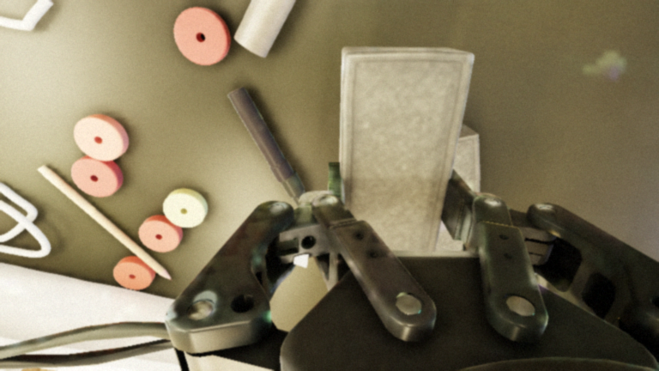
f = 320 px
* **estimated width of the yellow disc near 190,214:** 36mm
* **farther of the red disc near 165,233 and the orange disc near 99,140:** the red disc
